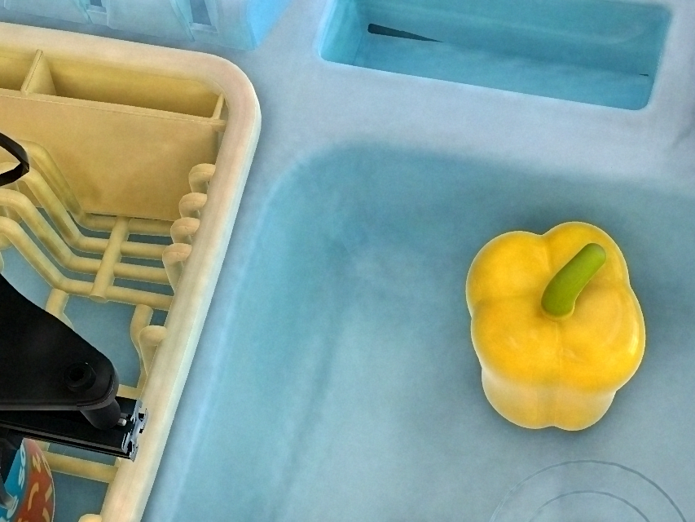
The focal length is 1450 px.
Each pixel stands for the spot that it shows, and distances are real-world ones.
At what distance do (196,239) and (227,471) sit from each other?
0.062 metres

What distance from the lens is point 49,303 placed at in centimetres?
42.0

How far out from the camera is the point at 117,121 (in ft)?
1.311

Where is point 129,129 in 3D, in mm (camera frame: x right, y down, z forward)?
(-60, -36, 401)

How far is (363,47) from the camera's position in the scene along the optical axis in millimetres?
449

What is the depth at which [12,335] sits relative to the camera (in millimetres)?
263

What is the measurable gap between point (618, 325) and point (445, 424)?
0.073 metres

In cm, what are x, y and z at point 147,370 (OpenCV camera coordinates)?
(-5.3, 2.9, 38.7)

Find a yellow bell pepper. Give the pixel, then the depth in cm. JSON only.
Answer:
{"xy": [590, 342], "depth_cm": 36.5}

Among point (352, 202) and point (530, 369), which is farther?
point (352, 202)

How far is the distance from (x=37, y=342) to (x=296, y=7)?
0.179 m

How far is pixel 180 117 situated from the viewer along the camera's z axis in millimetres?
393

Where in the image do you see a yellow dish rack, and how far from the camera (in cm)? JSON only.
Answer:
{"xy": [151, 105], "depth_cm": 41.5}

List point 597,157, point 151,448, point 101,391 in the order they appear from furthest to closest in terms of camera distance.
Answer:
point 597,157 > point 151,448 > point 101,391

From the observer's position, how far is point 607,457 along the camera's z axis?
0.410 m

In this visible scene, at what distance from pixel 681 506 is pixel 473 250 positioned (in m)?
0.094

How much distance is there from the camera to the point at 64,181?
42.1 cm

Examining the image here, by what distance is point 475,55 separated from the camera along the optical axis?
0.444 metres

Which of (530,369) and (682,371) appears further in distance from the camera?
(682,371)
